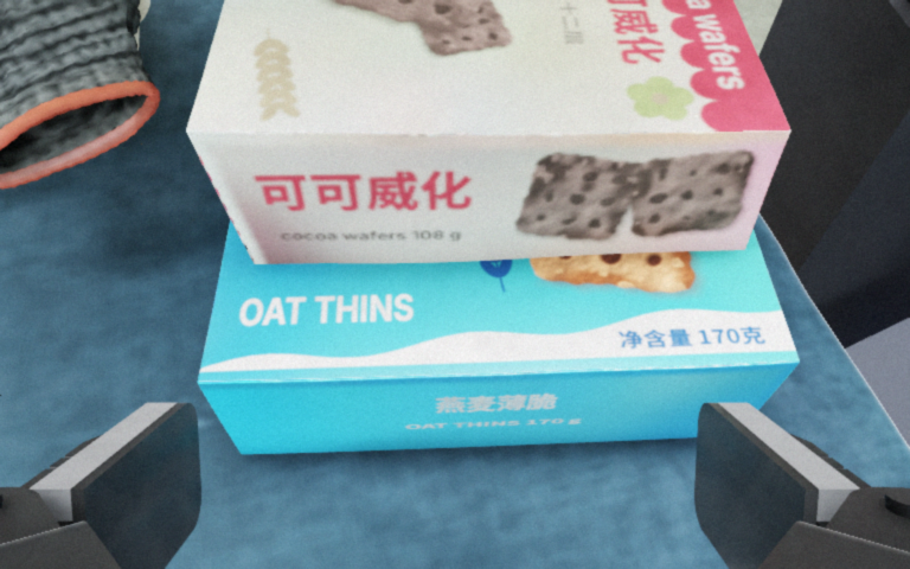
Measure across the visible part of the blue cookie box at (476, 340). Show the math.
Physical size ≈ 16.0 cm
Opposite edges: (207, 336), (794, 346)
Size in the image = √((794 − 207)² + (346 − 336)²) = 587 px
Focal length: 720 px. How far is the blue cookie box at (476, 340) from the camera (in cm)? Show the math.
Depth = focal length × physical size ÷ size in the image = 720 × 16.0 ÷ 587 = 19.6 cm
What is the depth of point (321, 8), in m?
0.206
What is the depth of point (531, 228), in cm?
20.2
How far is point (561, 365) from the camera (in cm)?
19.2
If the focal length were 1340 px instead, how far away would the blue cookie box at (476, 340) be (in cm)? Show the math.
Depth = focal length × physical size ÷ size in the image = 1340 × 16.0 ÷ 587 = 36.5 cm
